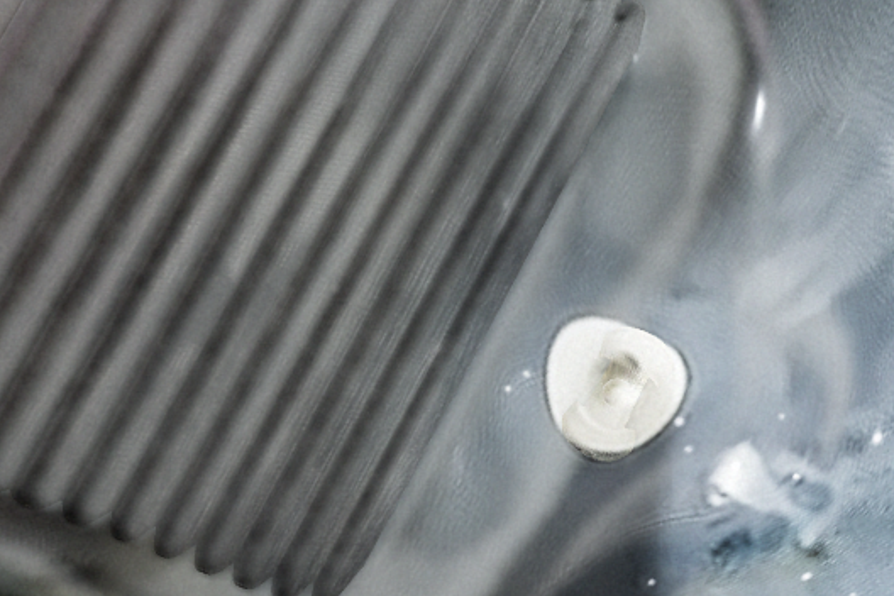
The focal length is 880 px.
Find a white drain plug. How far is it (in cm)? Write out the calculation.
Position in the image: (617, 397)
Edge pixels: (585, 455), (647, 333)
Apparent size = sqrt((647 - 585)^2 + (455 - 333)^2) = 137 px
True size ≈ 6.4 cm
Distance from the camera = focal length * true size / apparent size = 880 * 6.4 / 137 = 41.1 cm
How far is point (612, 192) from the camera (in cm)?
40.8
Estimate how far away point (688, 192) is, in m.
0.421
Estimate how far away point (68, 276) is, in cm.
36.7
